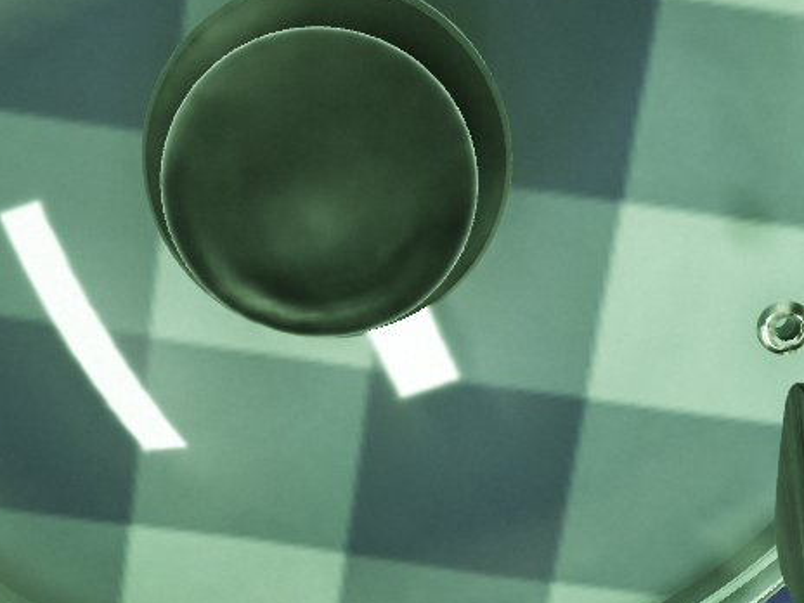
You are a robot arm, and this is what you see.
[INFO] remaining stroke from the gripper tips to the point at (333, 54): 5 cm.
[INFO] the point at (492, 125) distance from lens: 21 cm.
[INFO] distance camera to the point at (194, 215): 19 cm.
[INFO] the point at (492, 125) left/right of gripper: Right.
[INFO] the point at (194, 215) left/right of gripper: Left.
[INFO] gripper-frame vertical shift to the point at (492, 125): 2 cm up.
